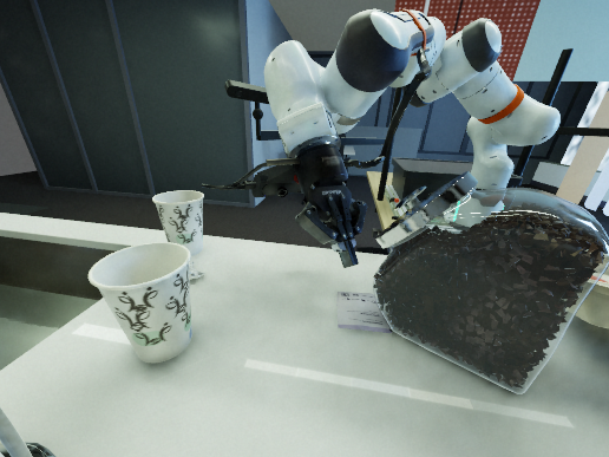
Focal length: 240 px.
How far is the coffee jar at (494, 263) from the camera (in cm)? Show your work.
Real span ≈ 19.8 cm
Endpoints: (447, 358), (531, 189)
Apparent span = √((531 - 447)² + (358 - 189)²) = 189 px
Depth = focal length · real span / apparent span = 240 · 19.8 / 189 = 25.1 cm
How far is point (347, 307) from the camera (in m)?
0.358
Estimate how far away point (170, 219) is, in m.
0.437
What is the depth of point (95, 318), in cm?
32.8
